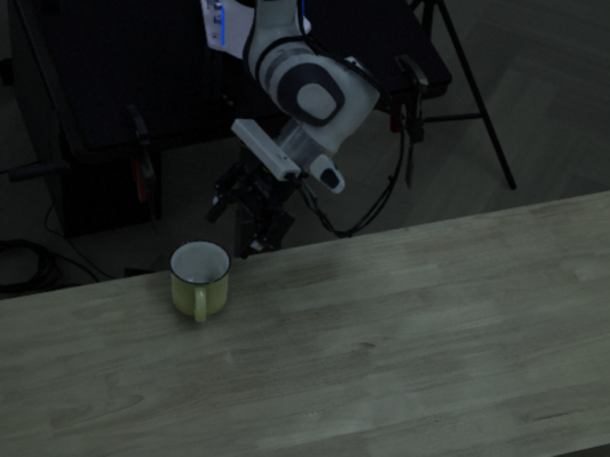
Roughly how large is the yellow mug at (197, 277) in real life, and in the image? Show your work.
Physical span ≈ 12.0 cm
Endpoints: (192, 315), (203, 240)
Apparent span = √((203 - 192)² + (315 - 240)²) = 76 px
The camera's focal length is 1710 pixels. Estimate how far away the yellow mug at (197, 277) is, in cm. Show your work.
Distance = focal length × physical span / apparent span = 1710 × 12.0 / 76 = 270.0 cm
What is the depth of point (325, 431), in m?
2.554
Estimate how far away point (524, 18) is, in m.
4.449
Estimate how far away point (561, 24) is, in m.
4.443
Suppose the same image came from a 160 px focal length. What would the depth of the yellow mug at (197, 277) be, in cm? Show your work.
Distance = focal length × physical span / apparent span = 160 × 12.0 / 76 = 25.3 cm
